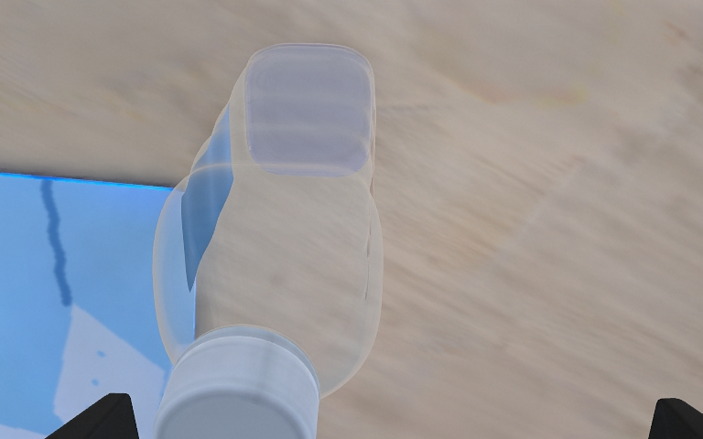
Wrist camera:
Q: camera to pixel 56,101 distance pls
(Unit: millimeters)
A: Somewhere near 347 millimeters.
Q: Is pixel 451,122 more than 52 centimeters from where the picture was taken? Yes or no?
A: No
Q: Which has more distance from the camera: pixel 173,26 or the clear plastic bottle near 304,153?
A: Probably pixel 173,26.
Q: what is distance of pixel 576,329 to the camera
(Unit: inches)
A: Somewhere near 15.6 inches.
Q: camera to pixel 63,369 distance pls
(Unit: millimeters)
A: Close to 408 millimeters.
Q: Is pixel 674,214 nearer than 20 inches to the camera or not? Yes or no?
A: Yes
